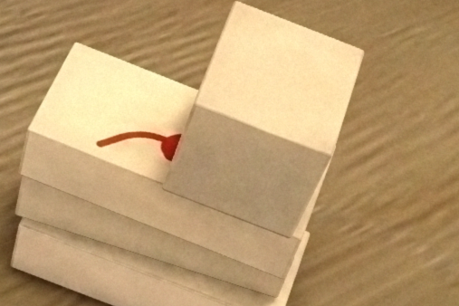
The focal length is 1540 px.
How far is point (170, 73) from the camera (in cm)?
40.6
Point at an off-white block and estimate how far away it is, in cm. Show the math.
Pixel: (269, 126)
Edges: (229, 215), (302, 26)
Size in pixels = √((302 − 229)² + (215 − 26)²) = 203 px
Actual size ≈ 4.1 cm
Depth = focal length × actual size / size in pixels = 1540 × 4.1 / 203 = 31.1 cm
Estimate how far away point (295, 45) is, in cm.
30.7
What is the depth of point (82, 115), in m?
0.323
